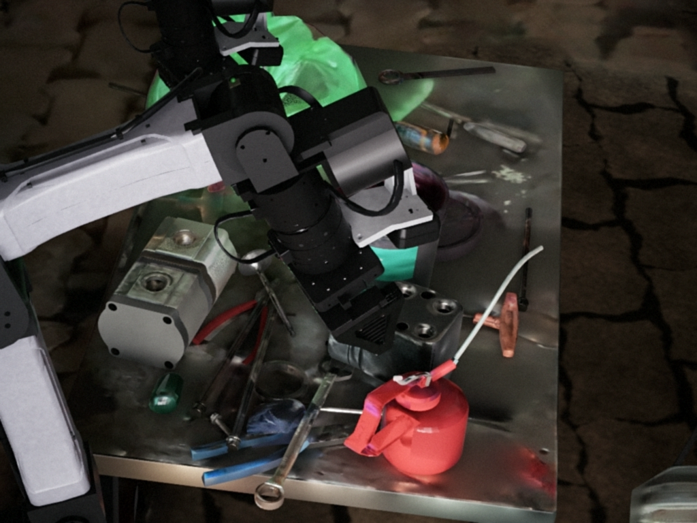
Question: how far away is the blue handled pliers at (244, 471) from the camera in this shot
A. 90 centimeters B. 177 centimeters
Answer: B. 177 centimeters

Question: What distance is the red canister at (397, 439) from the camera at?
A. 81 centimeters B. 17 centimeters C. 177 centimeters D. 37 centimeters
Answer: C. 177 centimeters

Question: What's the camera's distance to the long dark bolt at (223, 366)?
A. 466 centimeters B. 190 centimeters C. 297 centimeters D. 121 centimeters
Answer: B. 190 centimeters

